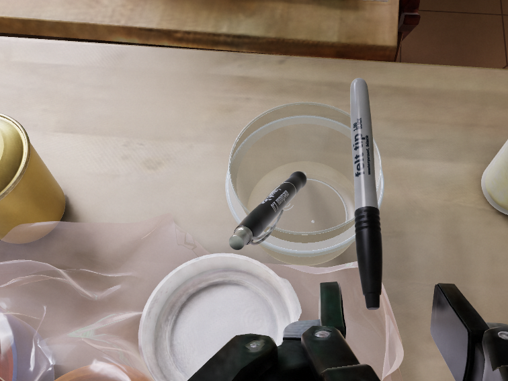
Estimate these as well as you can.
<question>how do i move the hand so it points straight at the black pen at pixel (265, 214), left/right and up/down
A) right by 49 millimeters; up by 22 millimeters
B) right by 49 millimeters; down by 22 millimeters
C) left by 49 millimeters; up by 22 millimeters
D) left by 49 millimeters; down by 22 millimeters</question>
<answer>C</answer>
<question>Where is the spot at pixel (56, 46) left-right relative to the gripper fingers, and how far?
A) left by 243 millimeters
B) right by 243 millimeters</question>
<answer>A</answer>
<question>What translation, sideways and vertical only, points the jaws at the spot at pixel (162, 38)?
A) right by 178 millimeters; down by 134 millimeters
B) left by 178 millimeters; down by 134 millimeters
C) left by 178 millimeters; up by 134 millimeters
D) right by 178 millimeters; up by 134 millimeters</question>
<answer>C</answer>
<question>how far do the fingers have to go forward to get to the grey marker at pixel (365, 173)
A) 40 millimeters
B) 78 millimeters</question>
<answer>B</answer>
